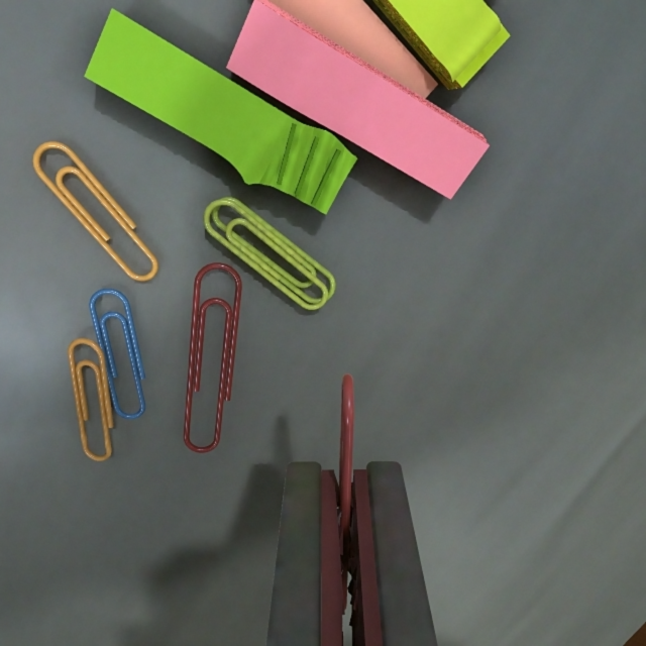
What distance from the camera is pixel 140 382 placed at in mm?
129

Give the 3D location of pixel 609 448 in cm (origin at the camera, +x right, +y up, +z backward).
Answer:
(8.2, -3.6, -15.5)

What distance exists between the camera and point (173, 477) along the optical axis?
0.460 ft

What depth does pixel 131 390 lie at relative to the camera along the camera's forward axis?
0.13 meters

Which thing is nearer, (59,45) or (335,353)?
(59,45)

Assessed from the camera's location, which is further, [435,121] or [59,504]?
[59,504]

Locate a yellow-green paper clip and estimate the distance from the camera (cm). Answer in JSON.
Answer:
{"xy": [231, 239], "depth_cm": 11.4}

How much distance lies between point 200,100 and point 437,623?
16.6 centimetres

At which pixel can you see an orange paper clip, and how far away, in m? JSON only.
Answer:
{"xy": [82, 405], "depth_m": 0.126}

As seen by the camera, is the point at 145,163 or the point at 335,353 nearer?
the point at 145,163

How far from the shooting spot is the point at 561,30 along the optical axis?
11.2 centimetres

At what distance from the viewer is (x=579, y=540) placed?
0.17 meters

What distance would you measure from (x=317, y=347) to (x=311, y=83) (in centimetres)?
5.9

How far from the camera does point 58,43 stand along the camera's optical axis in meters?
0.10

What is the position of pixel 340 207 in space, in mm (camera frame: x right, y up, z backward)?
(4, 25, -120)

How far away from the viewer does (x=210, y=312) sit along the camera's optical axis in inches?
4.92

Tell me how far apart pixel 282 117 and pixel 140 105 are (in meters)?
0.03

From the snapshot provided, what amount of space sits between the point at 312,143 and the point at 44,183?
55 mm

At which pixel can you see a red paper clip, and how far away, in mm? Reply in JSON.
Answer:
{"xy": [237, 299], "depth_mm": 122}

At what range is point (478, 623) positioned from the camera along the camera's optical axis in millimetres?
176
